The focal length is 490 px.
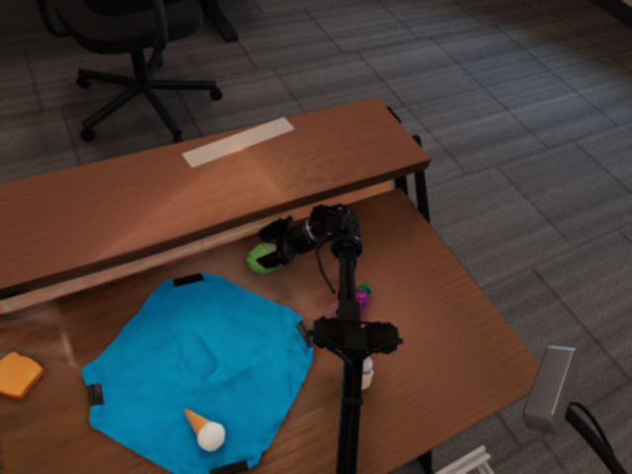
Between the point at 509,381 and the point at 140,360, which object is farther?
the point at 509,381

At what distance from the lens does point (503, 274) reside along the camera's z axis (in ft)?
6.11

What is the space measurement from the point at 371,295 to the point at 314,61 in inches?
77.99

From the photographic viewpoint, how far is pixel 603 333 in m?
1.75

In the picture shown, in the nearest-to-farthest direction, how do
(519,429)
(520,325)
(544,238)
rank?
(519,429) → (520,325) → (544,238)

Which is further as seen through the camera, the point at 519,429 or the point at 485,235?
the point at 485,235

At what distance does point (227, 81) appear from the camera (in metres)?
2.39

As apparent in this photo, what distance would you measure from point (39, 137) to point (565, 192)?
7.390ft

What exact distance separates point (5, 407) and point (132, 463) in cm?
20.4

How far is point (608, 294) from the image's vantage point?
1.86m

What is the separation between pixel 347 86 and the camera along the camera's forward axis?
8.128 feet

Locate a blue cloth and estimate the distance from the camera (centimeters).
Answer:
(160, 370), 75.4 centimeters

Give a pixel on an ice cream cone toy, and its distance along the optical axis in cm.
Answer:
[210,430], 67.3 cm

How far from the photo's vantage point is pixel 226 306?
834 millimetres

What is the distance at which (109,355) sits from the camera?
760 millimetres

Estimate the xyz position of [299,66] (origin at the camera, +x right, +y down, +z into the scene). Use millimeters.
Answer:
(-84, -877, 2535)

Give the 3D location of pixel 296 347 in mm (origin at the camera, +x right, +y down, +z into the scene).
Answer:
(-31, 179, 799)

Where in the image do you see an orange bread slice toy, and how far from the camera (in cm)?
[12, 368], 72.3 cm

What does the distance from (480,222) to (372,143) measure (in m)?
1.21

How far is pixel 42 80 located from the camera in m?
2.24
